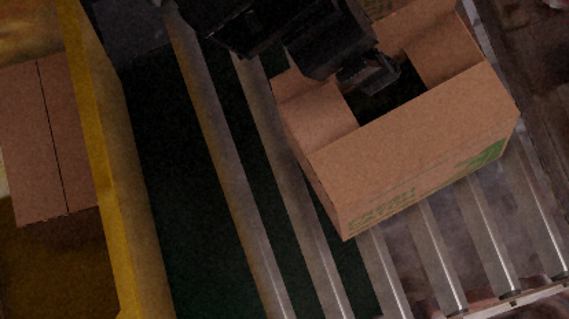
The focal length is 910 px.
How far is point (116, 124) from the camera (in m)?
0.96
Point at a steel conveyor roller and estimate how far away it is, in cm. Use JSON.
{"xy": [193, 62], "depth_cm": 92.9}
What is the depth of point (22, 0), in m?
0.90
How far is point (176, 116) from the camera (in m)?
1.09
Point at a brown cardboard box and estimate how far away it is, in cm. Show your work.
Position in the image: (407, 168)
Opposite edges: (299, 164), (488, 61)
Apparent size = √((488 − 299)² + (164 − 61)²) = 215 px
True size ≈ 18.4 cm
Depth = focal length × true size ÷ apparent size = 910 × 18.4 ÷ 215 = 77.9 cm
